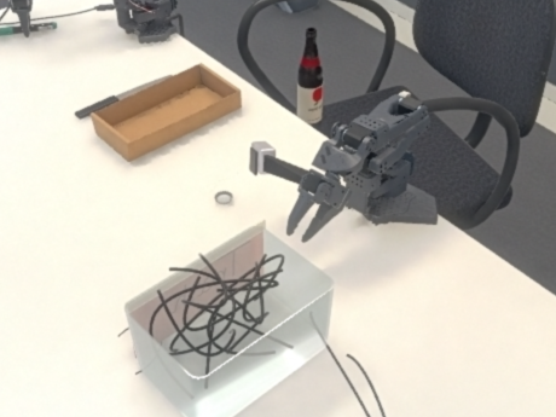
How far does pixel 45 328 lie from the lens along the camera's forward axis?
1142 millimetres

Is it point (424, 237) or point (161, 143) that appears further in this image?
point (161, 143)

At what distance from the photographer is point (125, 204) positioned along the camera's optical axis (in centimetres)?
133.9

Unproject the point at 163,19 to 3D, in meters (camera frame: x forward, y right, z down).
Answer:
(1.745, -0.245, -0.405)

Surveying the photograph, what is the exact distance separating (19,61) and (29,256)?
1.986ft

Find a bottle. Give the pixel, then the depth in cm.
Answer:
(311, 59), 179.5 cm

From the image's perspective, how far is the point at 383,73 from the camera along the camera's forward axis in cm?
206.0

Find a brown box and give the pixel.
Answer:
(206,97)

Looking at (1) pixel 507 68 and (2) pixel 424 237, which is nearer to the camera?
(2) pixel 424 237

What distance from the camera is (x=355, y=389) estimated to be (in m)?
1.063

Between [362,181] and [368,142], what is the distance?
89 millimetres

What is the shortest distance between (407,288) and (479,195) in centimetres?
62.7

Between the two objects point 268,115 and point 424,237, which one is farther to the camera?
point 268,115

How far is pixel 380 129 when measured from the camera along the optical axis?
46.43 inches

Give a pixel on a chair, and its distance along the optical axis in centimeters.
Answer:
(502,54), 173.5 centimeters

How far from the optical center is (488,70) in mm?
1795

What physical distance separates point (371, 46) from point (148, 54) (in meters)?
1.629

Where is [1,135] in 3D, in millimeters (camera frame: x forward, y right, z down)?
(1489, -508, -133)

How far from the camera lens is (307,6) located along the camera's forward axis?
337.4 centimetres

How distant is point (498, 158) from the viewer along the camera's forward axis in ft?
8.633
